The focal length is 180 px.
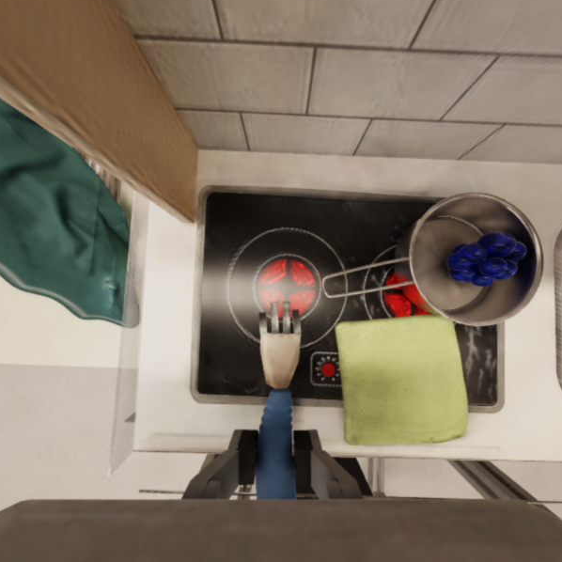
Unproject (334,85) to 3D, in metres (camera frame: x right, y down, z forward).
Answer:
(0.034, -0.124, 0.119)

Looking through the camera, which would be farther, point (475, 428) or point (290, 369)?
point (475, 428)

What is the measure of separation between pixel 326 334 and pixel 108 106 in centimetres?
19.2

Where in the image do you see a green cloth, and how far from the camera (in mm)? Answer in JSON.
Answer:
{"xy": [380, 381], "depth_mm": 152}

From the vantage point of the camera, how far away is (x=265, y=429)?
0.099 metres

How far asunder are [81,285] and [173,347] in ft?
2.273

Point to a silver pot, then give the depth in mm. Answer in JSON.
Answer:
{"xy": [487, 308], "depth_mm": 148}

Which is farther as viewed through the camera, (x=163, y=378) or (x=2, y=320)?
(x=2, y=320)

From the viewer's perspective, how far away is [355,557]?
0.048 m

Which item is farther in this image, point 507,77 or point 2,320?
point 2,320

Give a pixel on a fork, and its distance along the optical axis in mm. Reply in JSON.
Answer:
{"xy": [275, 361], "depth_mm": 109}

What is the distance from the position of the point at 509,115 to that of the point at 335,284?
169mm

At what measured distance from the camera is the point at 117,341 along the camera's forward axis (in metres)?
0.683

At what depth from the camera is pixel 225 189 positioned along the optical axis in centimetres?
16.9

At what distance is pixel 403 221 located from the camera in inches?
6.58

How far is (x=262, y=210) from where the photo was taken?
168 mm

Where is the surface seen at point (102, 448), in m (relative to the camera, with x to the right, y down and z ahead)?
(-0.665, 0.628, 0.657)

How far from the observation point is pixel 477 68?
107 mm

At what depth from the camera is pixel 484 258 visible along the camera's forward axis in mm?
137

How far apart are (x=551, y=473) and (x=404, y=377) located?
122.0 cm
